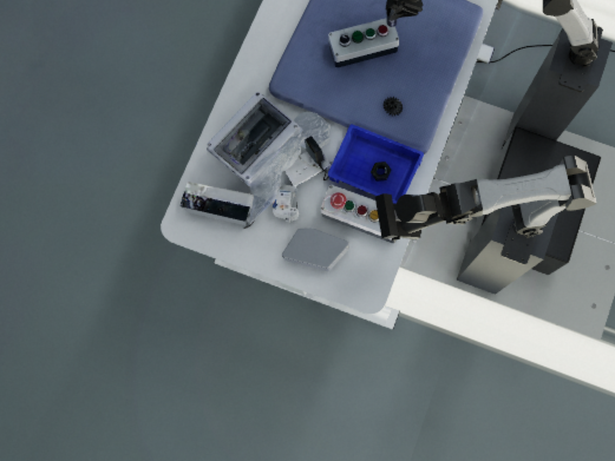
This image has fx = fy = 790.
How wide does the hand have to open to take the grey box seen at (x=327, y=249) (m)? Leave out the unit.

0.09

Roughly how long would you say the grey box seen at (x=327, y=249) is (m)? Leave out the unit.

0.14

